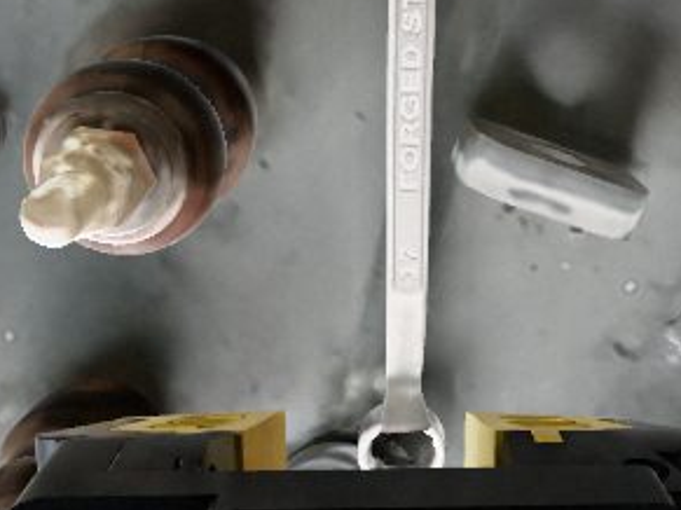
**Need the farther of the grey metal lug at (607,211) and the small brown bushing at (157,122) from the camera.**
The grey metal lug

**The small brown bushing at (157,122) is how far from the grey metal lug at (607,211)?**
4.7 inches

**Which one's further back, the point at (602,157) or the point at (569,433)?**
The point at (602,157)

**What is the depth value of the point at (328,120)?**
11.0 inches

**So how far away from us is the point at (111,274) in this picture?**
11.7 inches

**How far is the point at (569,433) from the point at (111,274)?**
7.9 inches

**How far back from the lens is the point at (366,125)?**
11.0 inches

